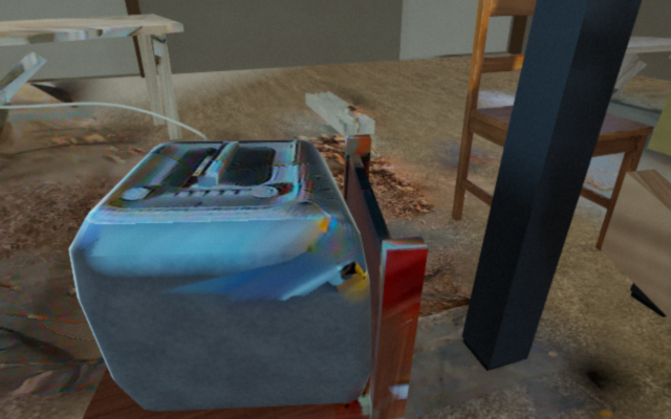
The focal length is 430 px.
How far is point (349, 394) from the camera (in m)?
0.557
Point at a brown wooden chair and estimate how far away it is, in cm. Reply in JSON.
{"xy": [490, 127], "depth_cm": 142.1}
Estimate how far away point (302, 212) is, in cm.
46.1
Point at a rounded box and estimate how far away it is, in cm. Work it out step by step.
Position in the image: (254, 288)
Edge pixels: (74, 280), (366, 267)
Size in the image = sqrt((366 - 74)**2 + (280 - 267)**2) = 292 px
True size ~ 31.2 cm
Depth = focal length * true size / size in the image = 430 * 31.2 / 292 = 45.9 cm
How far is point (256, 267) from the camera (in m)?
0.456
